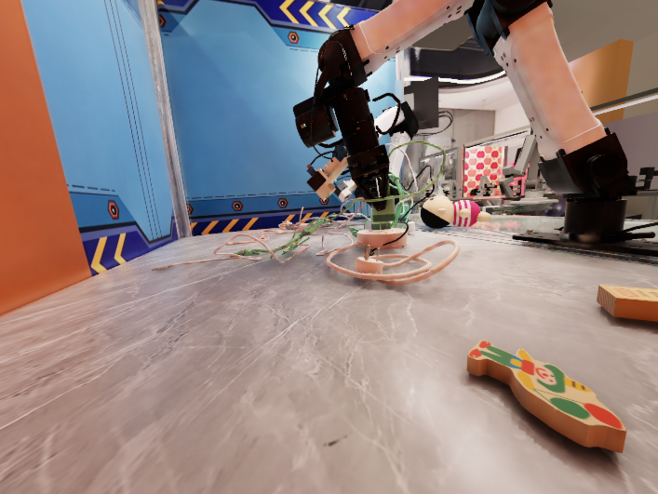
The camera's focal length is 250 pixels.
the small yellow block seen at <639, 309> camera range = 7 inches
sensor-to-plush cartoon doll seen at <439, 215> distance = 27 inches
distance from camera to point <390, 374> = 5 inches
depth reading for point <525, 420> = 4 inches
